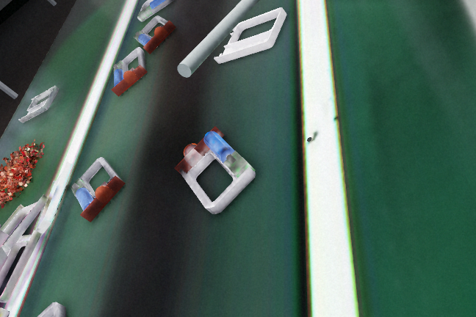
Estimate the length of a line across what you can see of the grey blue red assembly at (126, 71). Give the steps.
Real size: about 7.3 cm
Edge pixels: (113, 83), (144, 57)
Size in pixels = sqrt((144 - 113)^2 + (83 - 57)^2) = 40 px
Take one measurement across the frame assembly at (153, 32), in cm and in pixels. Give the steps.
Real size: about 6.3 cm
Edge pixels: (142, 44), (166, 20)
Size in pixels = sqrt((166 - 142)^2 + (44 - 20)^2) = 34 px
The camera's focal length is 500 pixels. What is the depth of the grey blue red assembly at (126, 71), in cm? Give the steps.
Distance = focal length * real size / size in pixels = 500 * 7.3 / 40 = 91.2 cm
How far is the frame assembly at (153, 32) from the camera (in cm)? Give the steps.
Distance = focal length * real size / size in pixels = 500 * 6.3 / 34 = 92.6 cm
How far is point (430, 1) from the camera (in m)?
0.486
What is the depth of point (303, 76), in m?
0.540
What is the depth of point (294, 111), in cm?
51.8
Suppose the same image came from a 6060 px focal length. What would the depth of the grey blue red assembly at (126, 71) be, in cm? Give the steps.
Distance = focal length * real size / size in pixels = 6060 * 7.3 / 40 = 1106.0 cm
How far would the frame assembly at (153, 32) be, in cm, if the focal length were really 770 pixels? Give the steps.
Distance = focal length * real size / size in pixels = 770 * 6.3 / 34 = 142.7 cm
